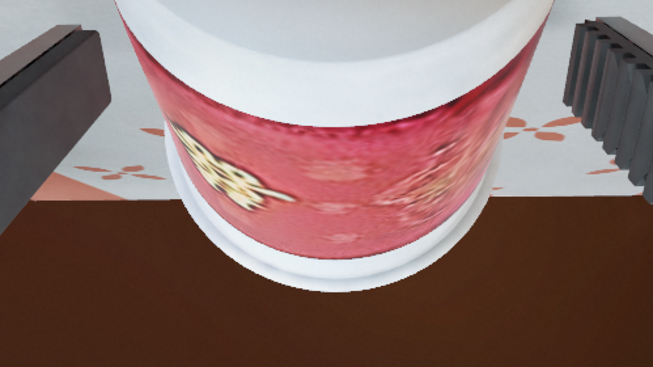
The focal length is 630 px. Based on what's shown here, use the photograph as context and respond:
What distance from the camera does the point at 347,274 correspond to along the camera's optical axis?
125mm

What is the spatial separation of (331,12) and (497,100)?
2.4 centimetres

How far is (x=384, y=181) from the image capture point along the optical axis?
81 mm

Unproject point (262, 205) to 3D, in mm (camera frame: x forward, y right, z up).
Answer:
(94, -10, -3)

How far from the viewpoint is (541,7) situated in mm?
63

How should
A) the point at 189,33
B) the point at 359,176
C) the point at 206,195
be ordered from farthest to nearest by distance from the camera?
1. the point at 206,195
2. the point at 359,176
3. the point at 189,33

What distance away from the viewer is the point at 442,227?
120mm

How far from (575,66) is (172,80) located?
2.25 inches

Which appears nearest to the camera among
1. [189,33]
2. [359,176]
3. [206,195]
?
[189,33]

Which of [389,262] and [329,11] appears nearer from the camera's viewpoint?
[329,11]

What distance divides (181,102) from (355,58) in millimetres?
23

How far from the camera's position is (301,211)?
0.09 metres

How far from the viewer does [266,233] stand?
0.11 m

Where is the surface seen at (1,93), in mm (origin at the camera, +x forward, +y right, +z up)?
(69, -36, 10)

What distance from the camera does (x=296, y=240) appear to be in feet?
0.35

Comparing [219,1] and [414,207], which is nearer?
[219,1]

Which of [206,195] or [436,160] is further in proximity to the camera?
[206,195]

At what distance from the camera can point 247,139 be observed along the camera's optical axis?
2.85 inches

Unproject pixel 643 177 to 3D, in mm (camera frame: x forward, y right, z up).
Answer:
(71, 36, 1)

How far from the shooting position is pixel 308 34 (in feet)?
0.21

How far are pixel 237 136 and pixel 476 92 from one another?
0.03 meters

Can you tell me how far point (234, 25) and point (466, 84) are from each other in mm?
25

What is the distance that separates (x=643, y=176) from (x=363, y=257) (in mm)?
54
